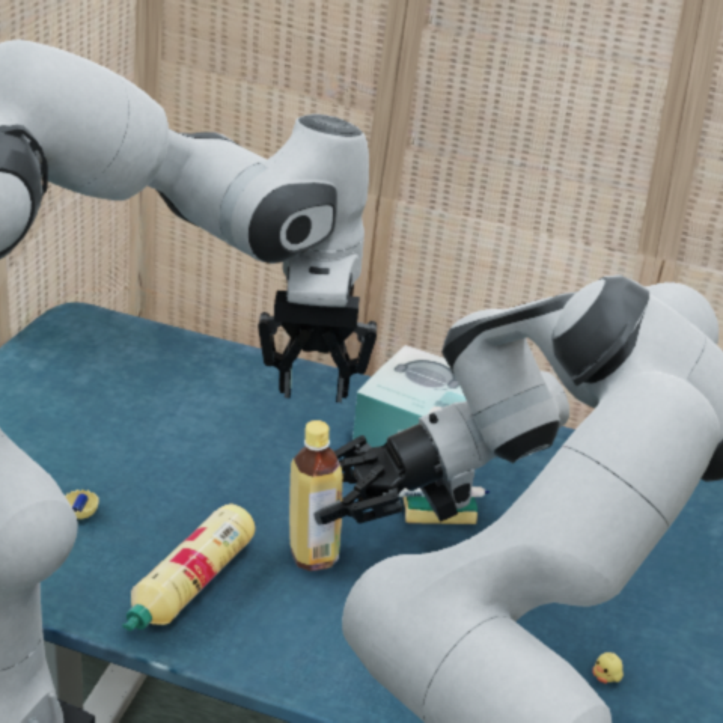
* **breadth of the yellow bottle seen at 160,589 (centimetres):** 6
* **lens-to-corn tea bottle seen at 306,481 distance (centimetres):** 157
